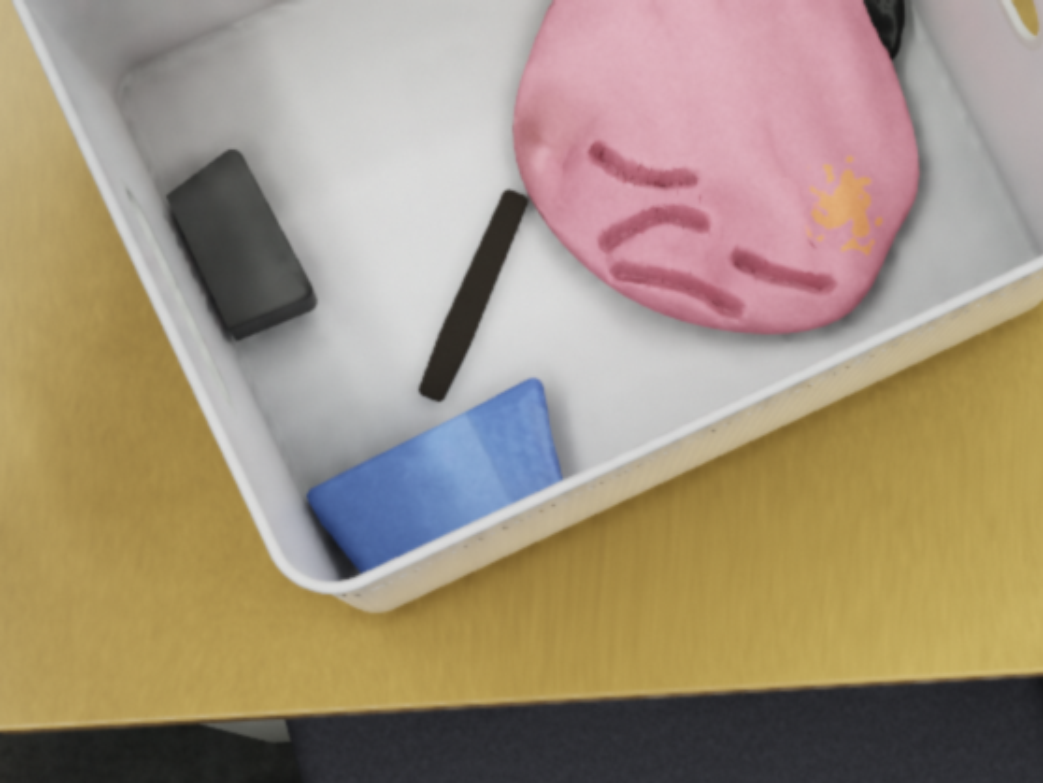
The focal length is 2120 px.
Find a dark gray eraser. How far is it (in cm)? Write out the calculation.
Location: (219, 238)
Edge pixels: (201, 170), (278, 324)
Apparent size = sqrt((278 - 201)**2 + (324 - 170)**2) = 172 px
Physical size ~ 7.5 cm
Depth = focal length * physical size / apparent size = 2120 * 7.5 / 172 = 92.4 cm
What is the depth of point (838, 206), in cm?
95.1
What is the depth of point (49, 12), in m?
0.857
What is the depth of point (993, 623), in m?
0.958
